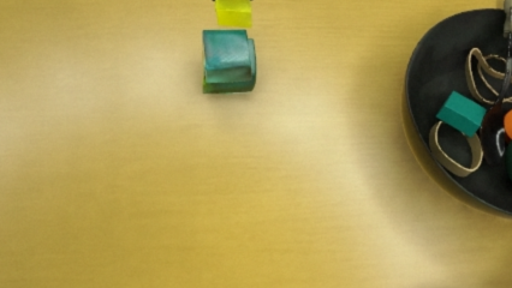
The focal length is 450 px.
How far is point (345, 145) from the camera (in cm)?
37.1
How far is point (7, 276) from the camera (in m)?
0.301
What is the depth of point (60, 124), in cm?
35.1
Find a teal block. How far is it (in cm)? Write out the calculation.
Pixel: (228, 61)
Opposite edges: (225, 30), (228, 81)
Apparent span = √((228 - 225)² + (81 - 30)²) = 51 px
Actual span ≈ 3.9 cm
Depth = focal length · actual span / apparent span = 450 · 3.9 / 51 = 34.4 cm
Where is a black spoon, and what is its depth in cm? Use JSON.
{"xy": [492, 129], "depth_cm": 38.0}
